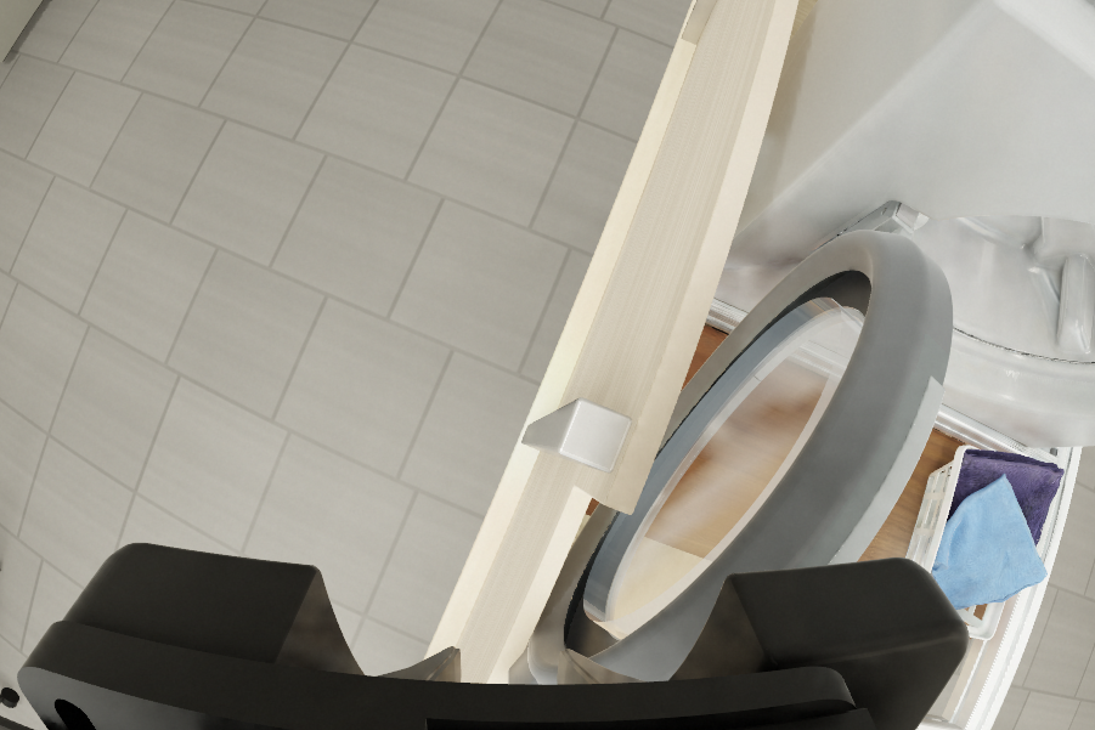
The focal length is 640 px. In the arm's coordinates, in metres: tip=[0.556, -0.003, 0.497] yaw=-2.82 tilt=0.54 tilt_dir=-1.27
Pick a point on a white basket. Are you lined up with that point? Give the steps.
White basket: at (931, 535)
Spot straight below the gripper: (504, 497)
Error right in the image ≈ 0.344 m
Error up in the image ≈ -0.028 m
Image right, in the arm's axes = (cos(yaw), sin(yaw)) = (cos(-2.82), sin(-2.82)) = (-0.949, -0.316)
Image up, in the arm's axes = (-sin(yaw), cos(yaw)) = (0.316, -0.949)
Move = error right × image right + error up × image up = 0.344 × (-0.949, -0.316) + (-0.028) × (0.316, -0.949) = (-0.335, -0.082) m
New position = tip + move = (0.556, -0.003) + (-0.335, -0.082) = (0.221, -0.085) m
Length of the move = √((-0.335)² + (-0.082)²) = 0.345 m
Lined up (within 0.02 m)? 0.345 ≥ 0.02, so no
